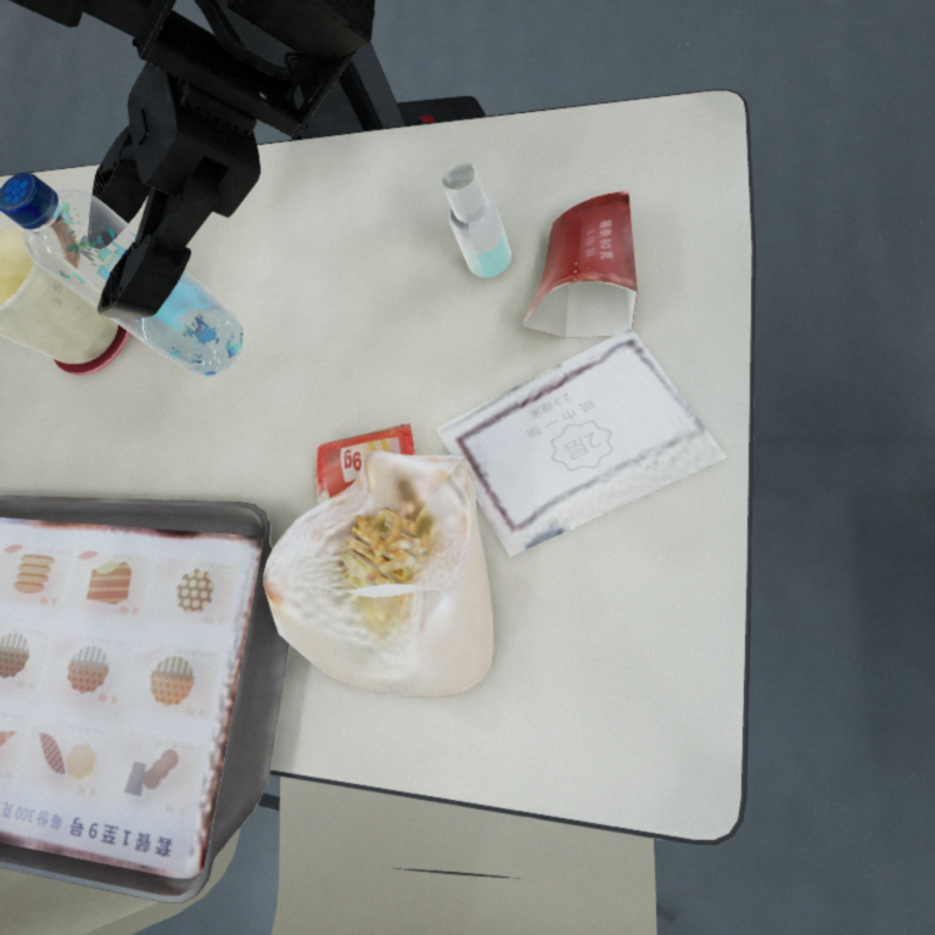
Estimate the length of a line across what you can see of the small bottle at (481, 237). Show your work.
Real size ≈ 3.8 cm
Edges: (460, 247), (503, 229)
Apparent size = sqrt((503 - 460)^2 + (247 - 229)^2) = 47 px
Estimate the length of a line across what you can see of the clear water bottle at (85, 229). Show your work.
Real size ≈ 5.9 cm
Edges: (52, 276), (104, 203)
Apparent size = sqrt((104 - 52)^2 + (276 - 203)^2) = 90 px
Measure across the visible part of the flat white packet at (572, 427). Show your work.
Real size ≈ 12.6 cm
Edges: (544, 371), (614, 508)
Apparent size = sqrt((614 - 544)^2 + (508 - 371)^2) = 154 px
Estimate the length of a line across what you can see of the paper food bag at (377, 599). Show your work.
Real size ≈ 17.1 cm
Edges: (361, 466), (390, 696)
Apparent size = sqrt((390 - 361)^2 + (696 - 466)^2) = 232 px
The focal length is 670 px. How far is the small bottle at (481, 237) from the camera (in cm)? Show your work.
Distance from the camera = focal length * real size / apparent size = 670 * 3.8 / 47 = 54.2 cm
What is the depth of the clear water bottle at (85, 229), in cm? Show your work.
Distance from the camera = focal length * real size / apparent size = 670 * 5.9 / 90 = 43.9 cm
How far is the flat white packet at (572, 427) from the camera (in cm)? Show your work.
Distance from the camera = focal length * real size / apparent size = 670 * 12.6 / 154 = 54.8 cm
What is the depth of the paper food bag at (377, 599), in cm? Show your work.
Distance from the camera = focal length * real size / apparent size = 670 * 17.1 / 232 = 49.4 cm
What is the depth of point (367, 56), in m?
0.934
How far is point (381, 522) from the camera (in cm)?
49.8
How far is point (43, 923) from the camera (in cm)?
77.1
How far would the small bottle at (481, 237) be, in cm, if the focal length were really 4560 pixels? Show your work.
Distance from the camera = focal length * real size / apparent size = 4560 * 3.8 / 47 = 368.7 cm
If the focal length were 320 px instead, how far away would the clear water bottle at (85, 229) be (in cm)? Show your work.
Distance from the camera = focal length * real size / apparent size = 320 * 5.9 / 90 = 21.0 cm
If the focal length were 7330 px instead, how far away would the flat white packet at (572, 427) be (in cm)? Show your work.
Distance from the camera = focal length * real size / apparent size = 7330 * 12.6 / 154 = 599.7 cm
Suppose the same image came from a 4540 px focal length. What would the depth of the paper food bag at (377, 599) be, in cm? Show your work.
Distance from the camera = focal length * real size / apparent size = 4540 * 17.1 / 232 = 334.6 cm
